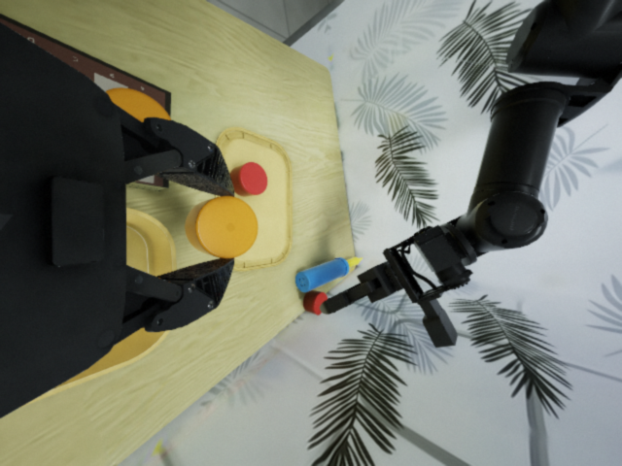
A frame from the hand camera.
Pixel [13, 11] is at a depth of 20.0cm.
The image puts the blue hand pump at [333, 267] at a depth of 53.3cm.
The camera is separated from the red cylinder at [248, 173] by 34.5cm.
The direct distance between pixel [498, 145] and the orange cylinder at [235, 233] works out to 38.4cm.
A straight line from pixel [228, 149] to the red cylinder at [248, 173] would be 5.8cm long.
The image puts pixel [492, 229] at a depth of 28.2cm.
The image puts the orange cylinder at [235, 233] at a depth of 18.6cm.
